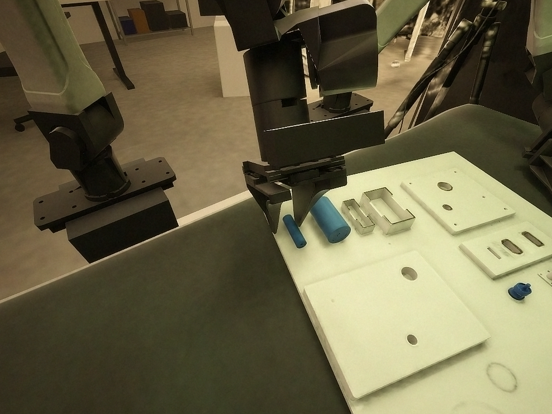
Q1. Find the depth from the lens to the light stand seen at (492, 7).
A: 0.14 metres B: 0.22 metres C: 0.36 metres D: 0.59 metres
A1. D

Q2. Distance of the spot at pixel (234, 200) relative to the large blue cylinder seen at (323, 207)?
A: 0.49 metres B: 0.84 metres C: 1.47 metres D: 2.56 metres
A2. B

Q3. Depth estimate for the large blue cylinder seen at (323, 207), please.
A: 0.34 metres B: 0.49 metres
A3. A

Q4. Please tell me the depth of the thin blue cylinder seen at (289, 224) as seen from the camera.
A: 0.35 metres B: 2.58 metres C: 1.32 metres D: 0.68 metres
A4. A

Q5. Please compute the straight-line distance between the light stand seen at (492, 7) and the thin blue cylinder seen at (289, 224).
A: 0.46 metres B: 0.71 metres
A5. B

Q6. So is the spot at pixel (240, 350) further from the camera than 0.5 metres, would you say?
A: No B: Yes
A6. A

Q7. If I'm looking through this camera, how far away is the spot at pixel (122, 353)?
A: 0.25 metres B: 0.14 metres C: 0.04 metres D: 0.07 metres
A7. A

